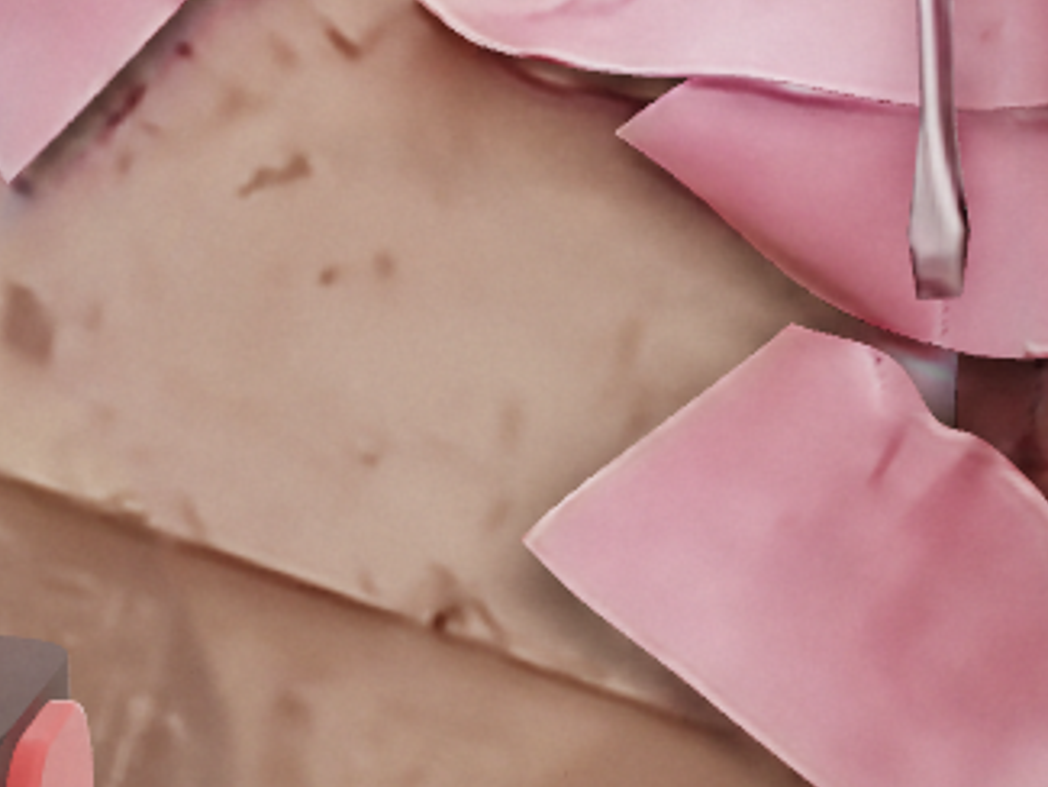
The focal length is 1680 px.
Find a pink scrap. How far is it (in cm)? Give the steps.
Pixel: (823, 630)
Edges: (774, 754), (1018, 469)
Apparent size = sqrt((1018 - 774)^2 + (754 - 469)^2) = 375 px
Actual size ≈ 5.6 cm
Depth = focal length * actual size / apparent size = 1680 * 5.6 / 375 = 25.1 cm
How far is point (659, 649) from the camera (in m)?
0.256
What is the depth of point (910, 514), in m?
0.243
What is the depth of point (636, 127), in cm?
25.0
